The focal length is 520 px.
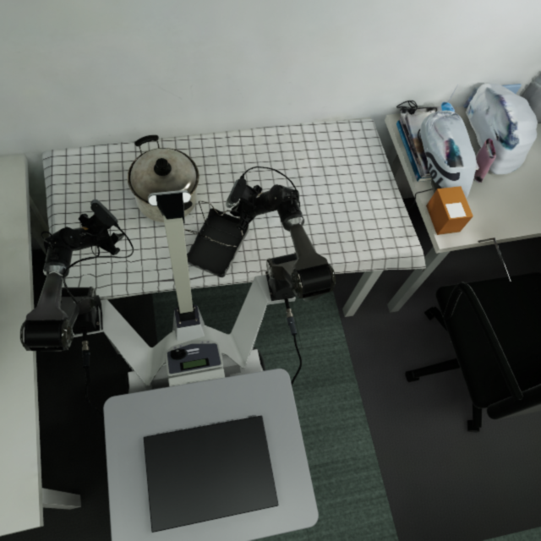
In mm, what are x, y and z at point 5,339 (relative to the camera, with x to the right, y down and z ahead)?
(-777, 202, 1535)

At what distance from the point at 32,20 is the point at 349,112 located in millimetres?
1110

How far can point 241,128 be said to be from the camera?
1.94 m

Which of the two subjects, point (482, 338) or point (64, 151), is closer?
point (64, 151)

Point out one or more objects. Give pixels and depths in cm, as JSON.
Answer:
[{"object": "dark grey rack", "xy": [212, 247], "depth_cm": 166.9}, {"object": "black office chair", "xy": [480, 322], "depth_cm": 176.9}, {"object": "dusky pink container", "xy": [484, 161], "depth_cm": 187.0}, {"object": "white plastic bag", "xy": [504, 120], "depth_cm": 184.5}]

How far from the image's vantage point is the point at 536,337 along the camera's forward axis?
79.80 inches

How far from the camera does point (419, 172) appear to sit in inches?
73.57

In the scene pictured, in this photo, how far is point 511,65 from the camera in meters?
1.95

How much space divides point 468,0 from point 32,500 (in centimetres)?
191.4

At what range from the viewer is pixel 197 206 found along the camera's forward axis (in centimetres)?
178.7

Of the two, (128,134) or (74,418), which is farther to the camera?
(74,418)

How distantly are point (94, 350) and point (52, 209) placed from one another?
789 mm

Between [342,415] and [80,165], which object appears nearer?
[80,165]

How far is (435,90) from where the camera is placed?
6.495ft

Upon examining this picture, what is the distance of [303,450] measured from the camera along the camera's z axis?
1.42 m

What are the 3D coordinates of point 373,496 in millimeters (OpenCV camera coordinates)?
(421, 927, 2146)

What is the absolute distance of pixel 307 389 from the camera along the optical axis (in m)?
2.31

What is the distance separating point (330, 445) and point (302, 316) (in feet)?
1.93
